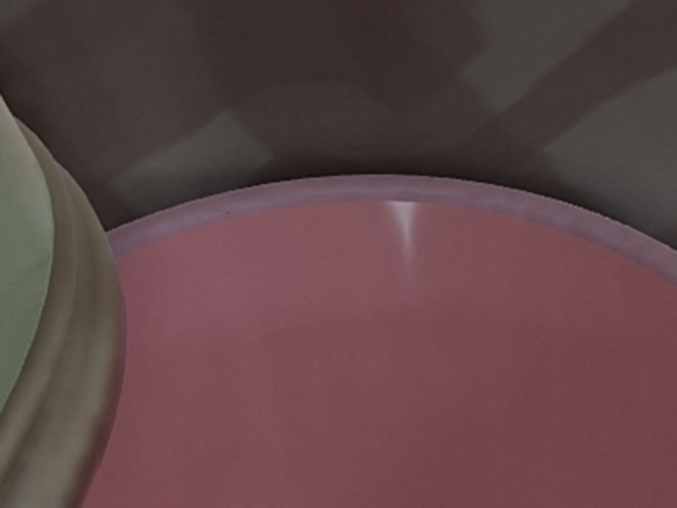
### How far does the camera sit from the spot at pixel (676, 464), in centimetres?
10.1 centimetres

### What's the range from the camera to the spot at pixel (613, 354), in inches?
4.0 inches

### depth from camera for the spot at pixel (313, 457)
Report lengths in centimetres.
11.8 centimetres

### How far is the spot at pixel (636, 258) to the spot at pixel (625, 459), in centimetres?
2.0 centimetres

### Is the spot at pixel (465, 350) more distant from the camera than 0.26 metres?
no

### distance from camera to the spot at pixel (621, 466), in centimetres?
10.7 centimetres

